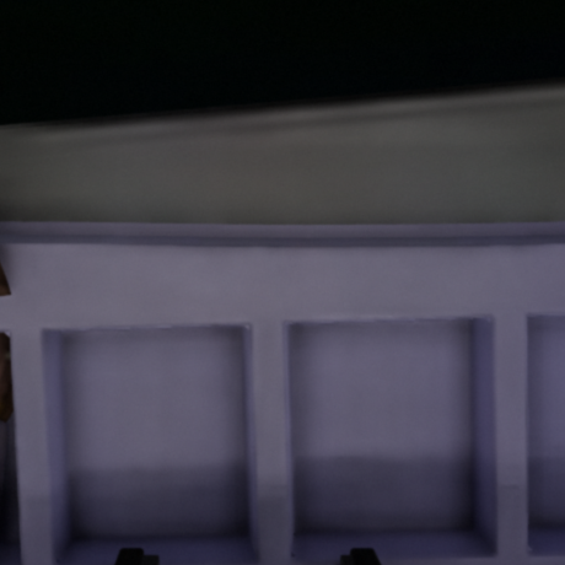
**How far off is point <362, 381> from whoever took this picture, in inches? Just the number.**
8.2

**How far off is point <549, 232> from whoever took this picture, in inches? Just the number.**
8.2

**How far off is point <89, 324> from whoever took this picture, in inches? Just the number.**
7.5

